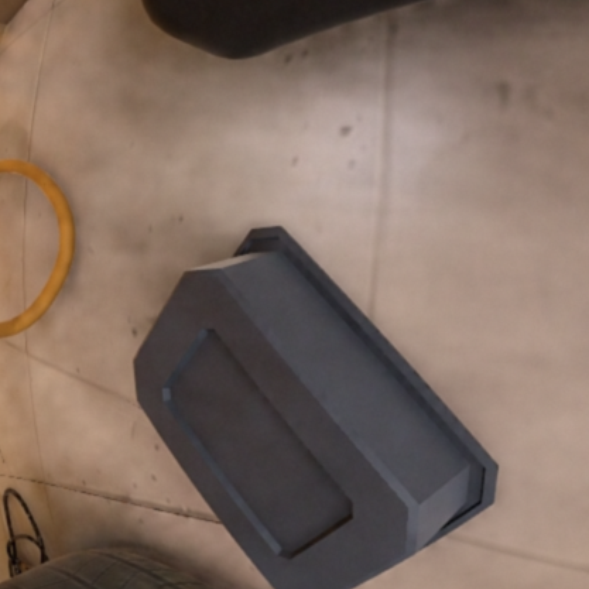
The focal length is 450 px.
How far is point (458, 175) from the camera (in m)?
0.18
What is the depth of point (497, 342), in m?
0.18
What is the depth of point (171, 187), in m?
0.28
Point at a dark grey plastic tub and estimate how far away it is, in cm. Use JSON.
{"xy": [355, 459], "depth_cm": 16.5}
